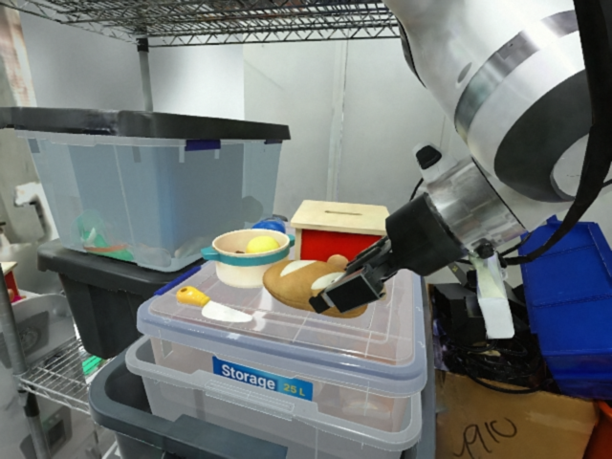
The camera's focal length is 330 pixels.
What is the direct line distance between the dark lid at 237,127 and the translucent storage box at 140,209?
My estimate is 26.4 cm.
What is the direct line distance between the surface at 76,259 and the surface at 601,44?
My estimate is 84.9 cm.
What is the direct line distance between the surface at 239,435 and the surface at 361,141?
My estimate is 129.6 cm.
